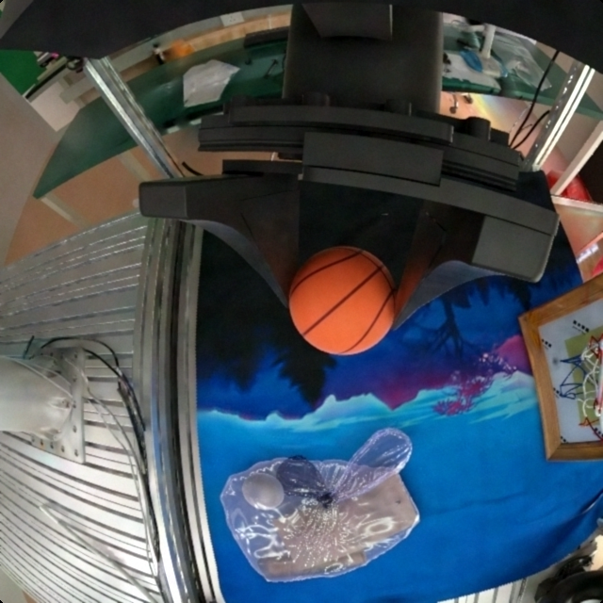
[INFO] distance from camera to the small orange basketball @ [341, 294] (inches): 5.5
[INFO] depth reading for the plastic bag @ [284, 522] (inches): 12.5
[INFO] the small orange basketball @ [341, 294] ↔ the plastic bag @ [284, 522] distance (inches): 14.0
